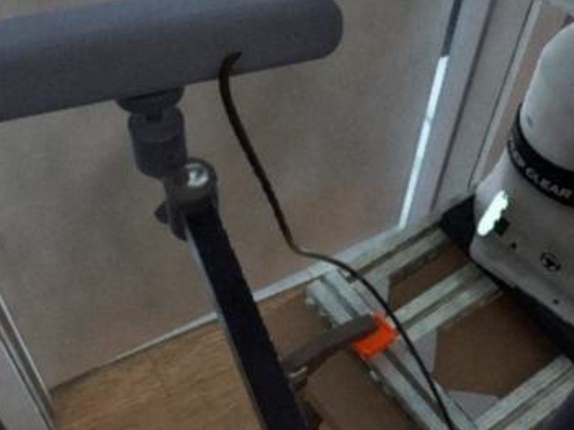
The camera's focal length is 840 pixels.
Determine whether the point at (130, 242) is positioned at a distance of less than 0.6m from the camera. Answer in JSON. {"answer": false}
Of the point at (440, 296) and the point at (97, 224), which has the smaller depth? Answer in JSON. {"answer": "point at (440, 296)"}
How far is the point at (7, 84) from me, looking through this camera? Give it in meters. Answer in JSON. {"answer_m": 0.33}
Which is more close to camera, the point at (489, 12) or the point at (216, 416)? Answer in JSON. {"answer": "point at (489, 12)"}
what is distance of the point at (5, 275) to the camera
Give it in meters. Answer in JSON. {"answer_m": 1.25}
